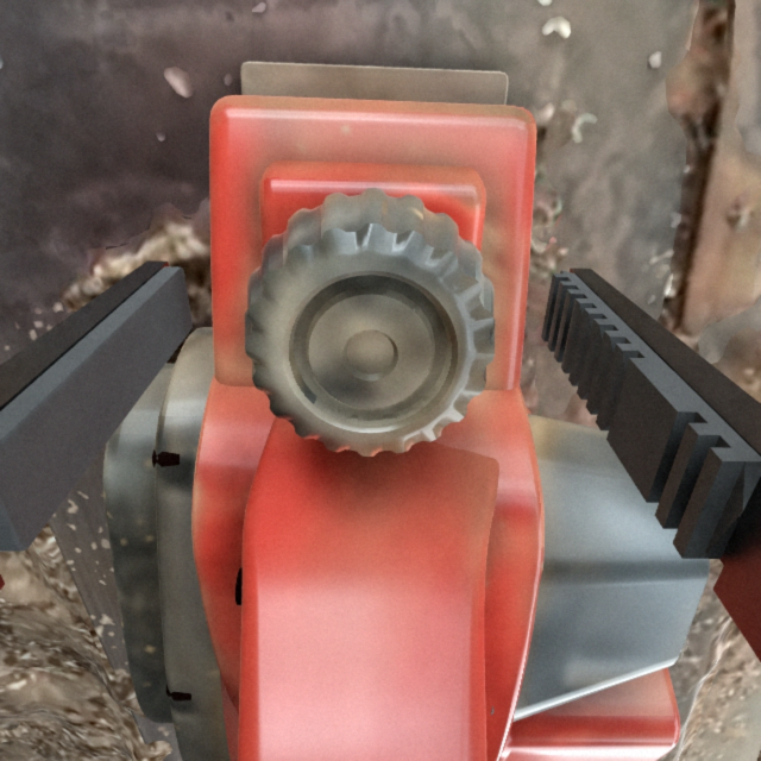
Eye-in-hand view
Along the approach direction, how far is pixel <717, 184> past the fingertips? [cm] 7.1 cm
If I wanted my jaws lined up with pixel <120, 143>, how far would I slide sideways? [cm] 7.2 cm left
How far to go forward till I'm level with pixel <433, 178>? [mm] 30 mm
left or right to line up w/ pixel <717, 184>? right
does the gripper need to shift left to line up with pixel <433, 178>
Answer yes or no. no
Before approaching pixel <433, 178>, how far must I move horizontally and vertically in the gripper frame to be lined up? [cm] 1.3 cm right / 1.6 cm up
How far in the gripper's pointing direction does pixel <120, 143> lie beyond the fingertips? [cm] 7.7 cm
